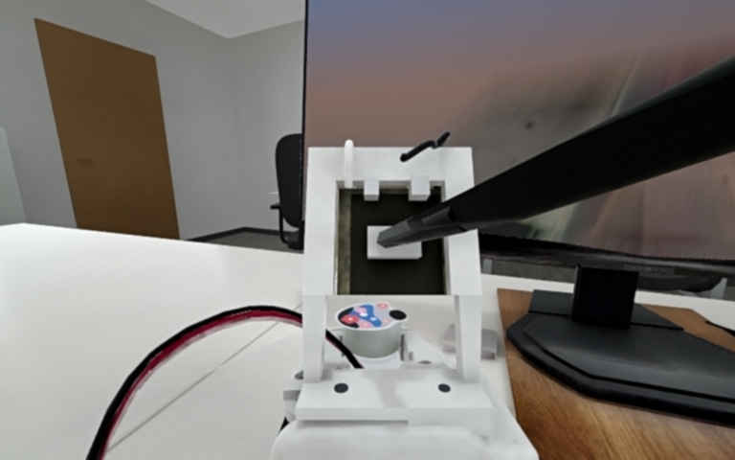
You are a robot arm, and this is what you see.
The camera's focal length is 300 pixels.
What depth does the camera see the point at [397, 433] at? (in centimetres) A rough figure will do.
7 centimetres
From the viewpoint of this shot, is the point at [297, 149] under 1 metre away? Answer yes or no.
no
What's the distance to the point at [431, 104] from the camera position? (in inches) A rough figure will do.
12 inches
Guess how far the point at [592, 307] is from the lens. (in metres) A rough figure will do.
0.34 metres
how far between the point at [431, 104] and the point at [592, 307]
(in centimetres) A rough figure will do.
29 centimetres
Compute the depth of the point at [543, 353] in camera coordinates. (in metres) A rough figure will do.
0.29 metres
